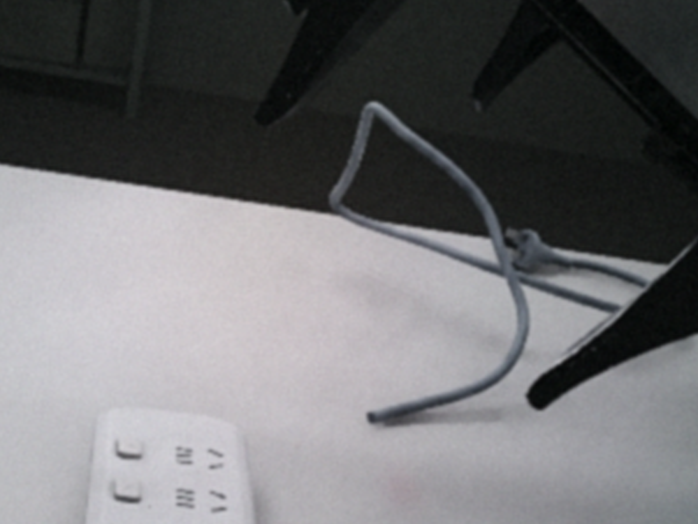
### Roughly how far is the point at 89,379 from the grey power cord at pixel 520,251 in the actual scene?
16.5 inches

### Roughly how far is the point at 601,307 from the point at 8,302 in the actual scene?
14.4 inches

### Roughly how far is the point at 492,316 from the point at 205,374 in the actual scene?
9.9 inches

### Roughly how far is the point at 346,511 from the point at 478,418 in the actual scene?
6.3 inches

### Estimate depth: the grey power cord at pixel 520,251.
47.3 inches

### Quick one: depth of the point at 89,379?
34.7 inches

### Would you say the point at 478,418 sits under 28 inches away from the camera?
No

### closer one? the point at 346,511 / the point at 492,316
The point at 346,511

